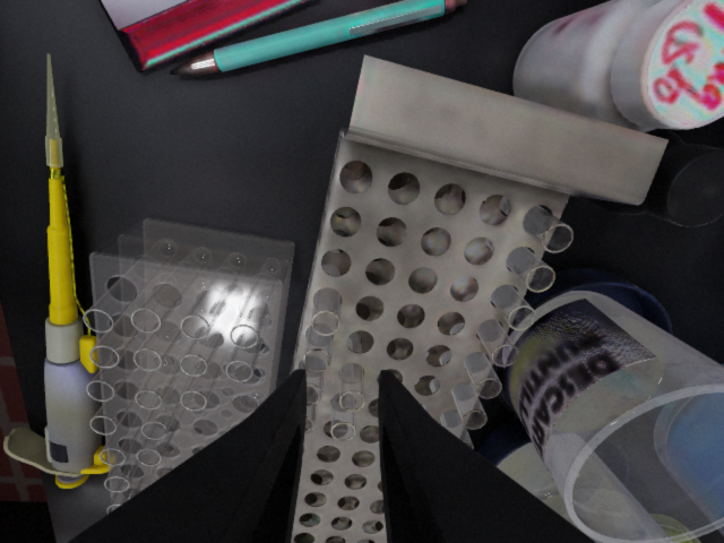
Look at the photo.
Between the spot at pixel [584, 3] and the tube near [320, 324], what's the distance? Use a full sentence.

A string stretched from the spot at pixel [584, 3] to the tube near [320, 324] would measure 0.193 meters.

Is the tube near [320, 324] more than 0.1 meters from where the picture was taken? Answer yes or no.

Yes.

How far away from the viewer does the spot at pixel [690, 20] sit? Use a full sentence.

The estimated depth of the spot at pixel [690, 20] from the camera is 0.112 meters.

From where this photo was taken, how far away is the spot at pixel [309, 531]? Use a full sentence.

In this image, the depth of the spot at pixel [309, 531] is roughly 0.238 meters.

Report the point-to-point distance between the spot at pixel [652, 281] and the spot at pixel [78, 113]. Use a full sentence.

As the crow flies, the spot at pixel [652, 281] to the spot at pixel [78, 113] is 0.338 meters.

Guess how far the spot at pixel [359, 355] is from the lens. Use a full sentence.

In camera coordinates, the spot at pixel [359, 355] has a depth of 0.187 meters.

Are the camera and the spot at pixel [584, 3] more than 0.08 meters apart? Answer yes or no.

Yes.

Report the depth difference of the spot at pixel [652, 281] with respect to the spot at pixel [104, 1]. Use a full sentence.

Along the viewing axis, the spot at pixel [652, 281] lies beyond the spot at pixel [104, 1] by 0.084 meters.

